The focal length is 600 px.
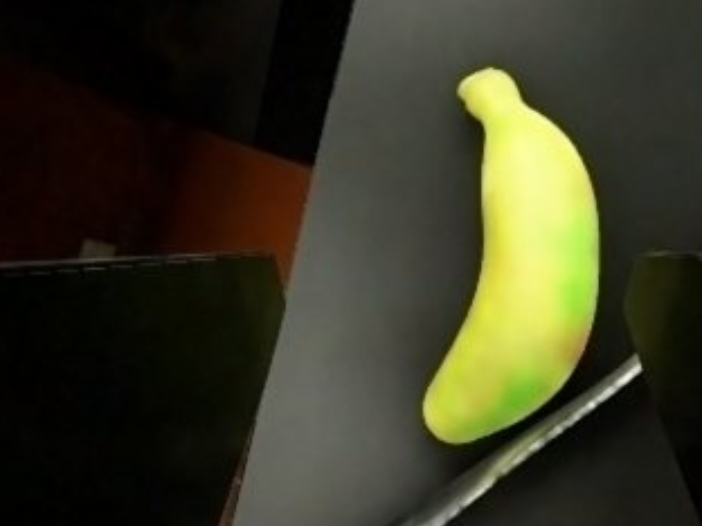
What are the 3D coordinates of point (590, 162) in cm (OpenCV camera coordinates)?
(6.7, -2.8, 15.9)

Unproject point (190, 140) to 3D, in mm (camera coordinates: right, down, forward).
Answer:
(-248, -195, 978)

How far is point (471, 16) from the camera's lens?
0.171 meters

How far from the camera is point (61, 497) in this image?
0.155 ft

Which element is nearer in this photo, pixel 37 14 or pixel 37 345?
pixel 37 345

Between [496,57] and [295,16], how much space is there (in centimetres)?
89.9

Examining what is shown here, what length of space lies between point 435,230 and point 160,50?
3.224ft

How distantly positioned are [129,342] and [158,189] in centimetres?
96.8

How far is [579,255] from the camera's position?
13.1 centimetres

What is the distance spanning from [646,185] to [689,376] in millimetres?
103

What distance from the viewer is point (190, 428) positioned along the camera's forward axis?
0.067m

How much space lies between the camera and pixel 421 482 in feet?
0.513

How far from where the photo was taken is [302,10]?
98.5cm

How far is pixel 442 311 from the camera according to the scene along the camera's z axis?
0.161 m

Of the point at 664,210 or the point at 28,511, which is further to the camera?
the point at 664,210

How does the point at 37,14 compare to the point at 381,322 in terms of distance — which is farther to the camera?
the point at 37,14

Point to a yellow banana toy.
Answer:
(538, 340)

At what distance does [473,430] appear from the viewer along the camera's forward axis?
5.51 inches
